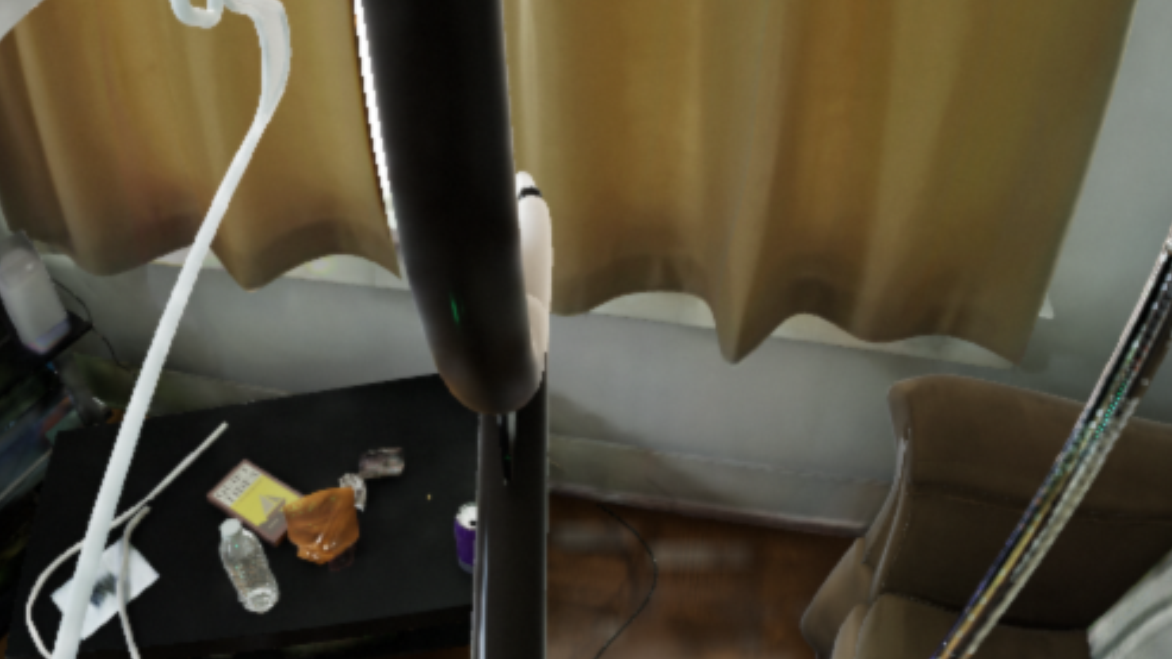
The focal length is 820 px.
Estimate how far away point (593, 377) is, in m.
1.759
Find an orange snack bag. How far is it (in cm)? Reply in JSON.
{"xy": [312, 522], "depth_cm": 127.3}
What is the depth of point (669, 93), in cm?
116.3
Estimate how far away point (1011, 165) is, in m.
1.074
